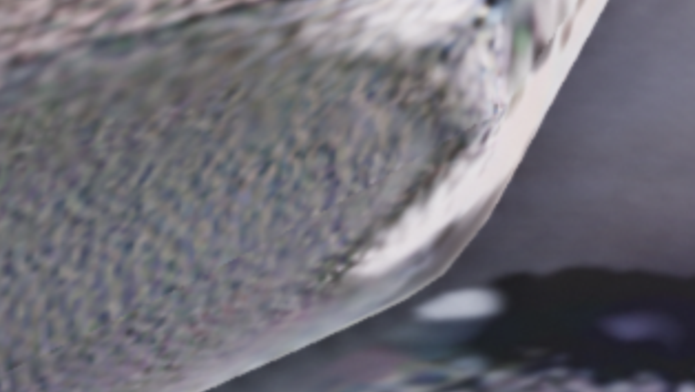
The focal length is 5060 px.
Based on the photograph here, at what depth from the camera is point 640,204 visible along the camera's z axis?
2.227 ft

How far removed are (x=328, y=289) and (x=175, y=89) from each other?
0.111ft

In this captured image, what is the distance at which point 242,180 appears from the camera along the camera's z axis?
60.4cm

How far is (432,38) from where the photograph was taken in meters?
0.622

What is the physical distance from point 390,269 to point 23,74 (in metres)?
0.055

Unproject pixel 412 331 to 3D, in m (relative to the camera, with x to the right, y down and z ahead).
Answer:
(0.008, 0.017, 0.652)

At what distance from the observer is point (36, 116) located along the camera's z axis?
0.603m

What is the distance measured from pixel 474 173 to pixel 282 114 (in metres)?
0.035

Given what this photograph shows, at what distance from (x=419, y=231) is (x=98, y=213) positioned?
53mm

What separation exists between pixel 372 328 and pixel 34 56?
0.066 metres

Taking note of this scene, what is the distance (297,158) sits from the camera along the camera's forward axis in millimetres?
609

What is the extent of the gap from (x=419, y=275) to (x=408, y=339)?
0.041ft

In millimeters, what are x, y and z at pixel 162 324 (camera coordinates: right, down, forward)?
(-22, 15, 604)

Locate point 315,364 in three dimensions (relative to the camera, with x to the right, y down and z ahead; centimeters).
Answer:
(-0.4, 2.1, 64.7)

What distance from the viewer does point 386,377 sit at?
64.3 centimetres

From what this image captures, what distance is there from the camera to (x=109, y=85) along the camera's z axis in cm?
60.9

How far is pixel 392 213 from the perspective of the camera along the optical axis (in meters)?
0.624

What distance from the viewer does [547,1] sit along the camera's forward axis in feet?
2.105
